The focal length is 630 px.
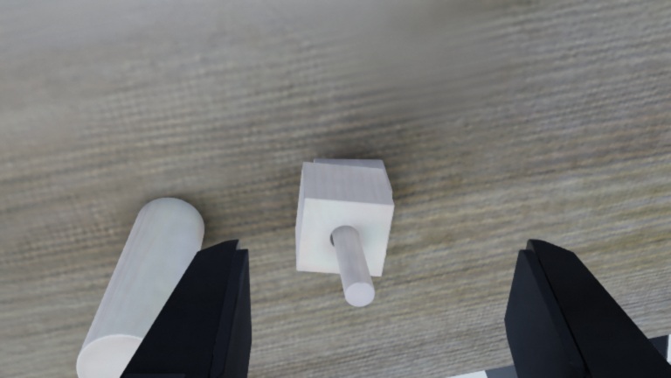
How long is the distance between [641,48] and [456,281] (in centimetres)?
12.9

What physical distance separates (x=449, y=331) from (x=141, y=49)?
0.641 ft

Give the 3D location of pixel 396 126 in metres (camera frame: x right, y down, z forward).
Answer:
(0.025, -0.026, 0.262)

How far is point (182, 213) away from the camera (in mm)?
262

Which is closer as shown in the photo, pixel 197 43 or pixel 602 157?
pixel 197 43

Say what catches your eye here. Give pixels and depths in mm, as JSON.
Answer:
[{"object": "thin wooden rod", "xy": [360, 290], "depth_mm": 184}, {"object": "light wooden cube", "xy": [330, 185], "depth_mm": 219}]

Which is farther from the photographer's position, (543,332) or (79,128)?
(79,128)

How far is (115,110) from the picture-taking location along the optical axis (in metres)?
0.251

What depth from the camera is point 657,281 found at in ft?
1.015

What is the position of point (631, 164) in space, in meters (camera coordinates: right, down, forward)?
(0.131, -0.011, 0.278)

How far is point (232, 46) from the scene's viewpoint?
243 millimetres

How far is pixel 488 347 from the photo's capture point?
32.2cm

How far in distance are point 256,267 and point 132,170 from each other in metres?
0.071

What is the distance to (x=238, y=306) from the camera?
10.8 centimetres

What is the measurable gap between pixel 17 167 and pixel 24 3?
6.8cm

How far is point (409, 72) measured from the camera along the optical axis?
252mm

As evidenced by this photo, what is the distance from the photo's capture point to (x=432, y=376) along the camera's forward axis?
12.92 inches

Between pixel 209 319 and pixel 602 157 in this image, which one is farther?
pixel 602 157
